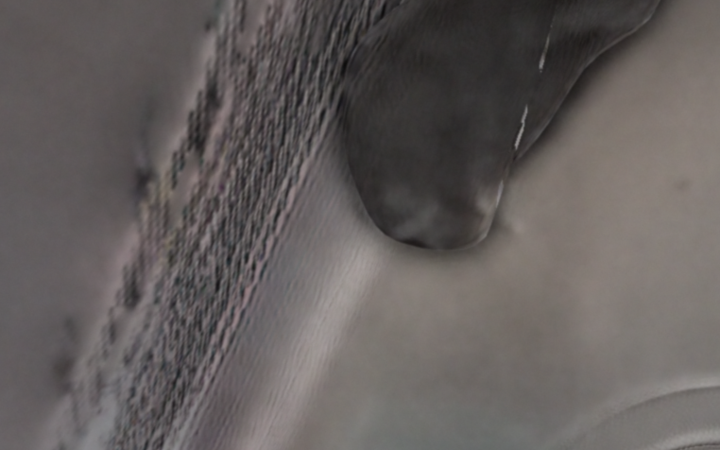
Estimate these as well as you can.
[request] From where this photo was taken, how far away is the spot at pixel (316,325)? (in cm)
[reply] 10.3 cm
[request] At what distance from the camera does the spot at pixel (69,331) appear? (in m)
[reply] 0.080 m
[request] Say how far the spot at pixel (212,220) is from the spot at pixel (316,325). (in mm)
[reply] 37 mm
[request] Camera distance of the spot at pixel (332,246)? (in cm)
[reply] 10.0 cm
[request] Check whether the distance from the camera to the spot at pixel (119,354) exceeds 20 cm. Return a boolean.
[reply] false
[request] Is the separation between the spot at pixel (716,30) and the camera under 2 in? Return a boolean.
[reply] false
